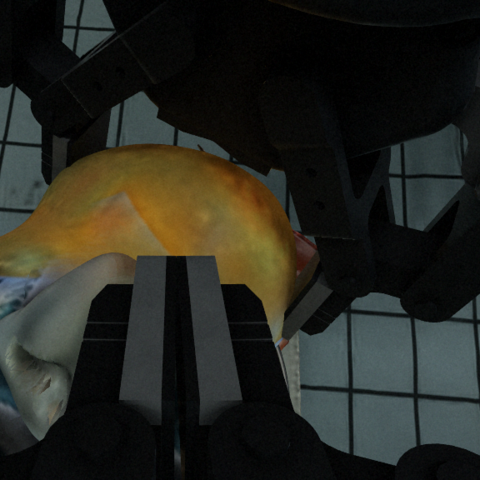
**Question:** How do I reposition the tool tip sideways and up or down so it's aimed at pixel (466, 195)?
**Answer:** 6.7 centimeters right / 0.6 centimeters up

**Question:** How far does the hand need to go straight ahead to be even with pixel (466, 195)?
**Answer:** 3.9 centimeters

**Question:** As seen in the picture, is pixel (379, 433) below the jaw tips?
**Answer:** yes

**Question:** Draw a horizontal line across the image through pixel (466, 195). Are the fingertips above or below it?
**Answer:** below

